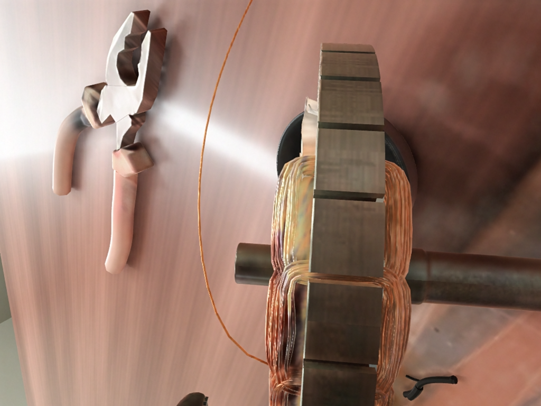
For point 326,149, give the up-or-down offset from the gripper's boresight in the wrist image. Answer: Estimate: 0.051 m up.
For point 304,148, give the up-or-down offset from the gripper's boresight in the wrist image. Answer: Estimate: 0.040 m up.
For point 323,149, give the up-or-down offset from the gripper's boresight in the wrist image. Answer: Estimate: 0.051 m up.
